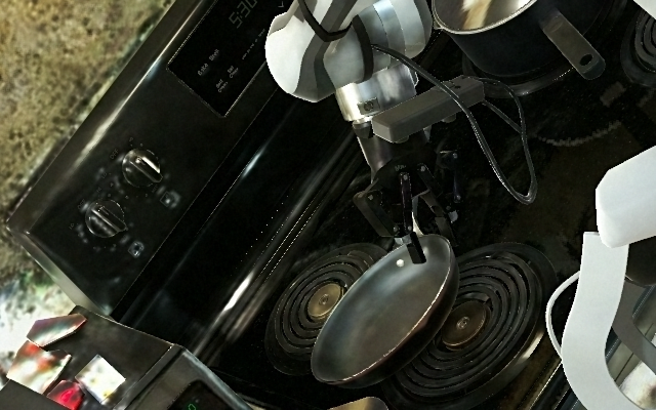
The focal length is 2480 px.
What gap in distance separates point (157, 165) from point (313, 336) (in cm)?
27.5

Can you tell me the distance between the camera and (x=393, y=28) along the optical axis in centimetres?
263.2

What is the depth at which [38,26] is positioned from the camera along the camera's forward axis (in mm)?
2944

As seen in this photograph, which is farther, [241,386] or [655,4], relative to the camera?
[241,386]

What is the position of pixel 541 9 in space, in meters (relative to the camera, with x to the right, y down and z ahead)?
(0.249, -0.228, 2.892)

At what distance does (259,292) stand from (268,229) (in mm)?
86

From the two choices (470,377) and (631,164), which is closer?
(631,164)

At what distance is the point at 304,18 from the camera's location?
100.36 inches

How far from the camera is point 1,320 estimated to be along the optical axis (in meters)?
2.983

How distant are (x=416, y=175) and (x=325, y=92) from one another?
0.671 ft

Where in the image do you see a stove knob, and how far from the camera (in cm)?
(145, 170), 290.9 cm

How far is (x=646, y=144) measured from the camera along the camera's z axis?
2.767 metres

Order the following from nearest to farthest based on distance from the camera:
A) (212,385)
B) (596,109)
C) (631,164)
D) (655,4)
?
1. (631,164)
2. (655,4)
3. (212,385)
4. (596,109)

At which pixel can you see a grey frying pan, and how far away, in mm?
(383,336), 2805 mm

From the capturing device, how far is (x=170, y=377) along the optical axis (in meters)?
2.644

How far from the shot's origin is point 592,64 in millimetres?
2730

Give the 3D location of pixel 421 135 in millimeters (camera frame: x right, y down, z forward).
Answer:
(105, -77, 2771)

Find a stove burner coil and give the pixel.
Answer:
[468,318]

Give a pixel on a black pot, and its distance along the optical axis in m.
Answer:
[543,23], 2.888 m

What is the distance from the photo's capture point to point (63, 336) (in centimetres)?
279.7

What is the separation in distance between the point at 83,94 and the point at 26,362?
1.203ft
